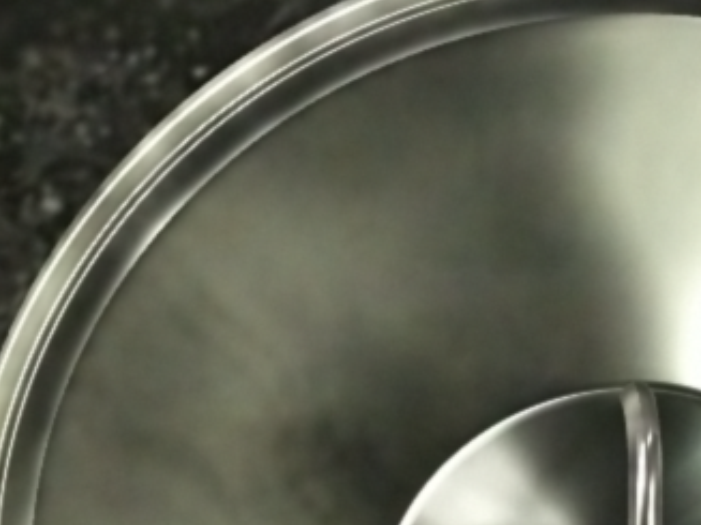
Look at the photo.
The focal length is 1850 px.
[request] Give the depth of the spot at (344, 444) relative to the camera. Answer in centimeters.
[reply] 16.7
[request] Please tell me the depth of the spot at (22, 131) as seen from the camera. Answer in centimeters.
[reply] 28.7
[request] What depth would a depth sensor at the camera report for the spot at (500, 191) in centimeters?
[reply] 16.3
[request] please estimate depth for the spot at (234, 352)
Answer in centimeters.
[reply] 16.7
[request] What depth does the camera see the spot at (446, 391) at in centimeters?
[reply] 16.5
